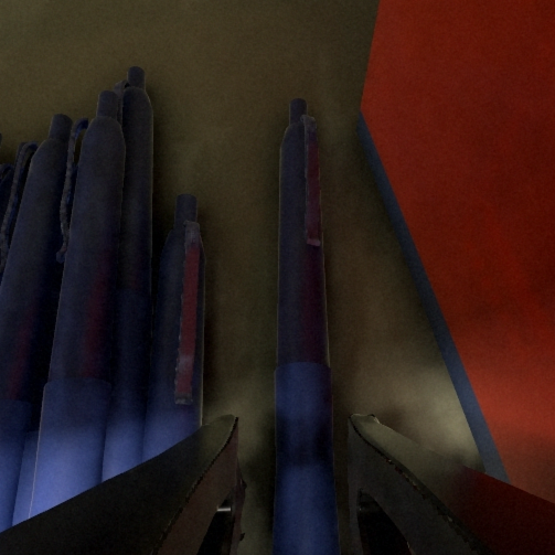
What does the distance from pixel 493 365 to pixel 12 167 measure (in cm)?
12.9

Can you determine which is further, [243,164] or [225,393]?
[243,164]

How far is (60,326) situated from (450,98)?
89 millimetres

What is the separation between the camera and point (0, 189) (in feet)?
0.39

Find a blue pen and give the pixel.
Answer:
(298, 457)

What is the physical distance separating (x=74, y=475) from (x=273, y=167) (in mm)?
96

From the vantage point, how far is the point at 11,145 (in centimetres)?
14.2

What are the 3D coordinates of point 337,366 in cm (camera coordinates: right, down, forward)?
(1.4, 2.1, 10.5)

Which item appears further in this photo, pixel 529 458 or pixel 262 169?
pixel 262 169

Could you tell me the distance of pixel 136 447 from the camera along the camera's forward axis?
0.286ft

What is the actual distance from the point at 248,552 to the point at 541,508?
0.206ft

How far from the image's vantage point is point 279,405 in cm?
9.2

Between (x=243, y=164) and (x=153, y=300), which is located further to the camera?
(x=243, y=164)

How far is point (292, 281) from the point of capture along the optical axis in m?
0.10

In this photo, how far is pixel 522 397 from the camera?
0.07 metres

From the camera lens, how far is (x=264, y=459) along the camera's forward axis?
3.72 inches

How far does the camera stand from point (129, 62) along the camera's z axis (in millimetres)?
163

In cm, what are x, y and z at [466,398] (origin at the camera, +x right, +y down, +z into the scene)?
(4.1, 2.6, 9.6)
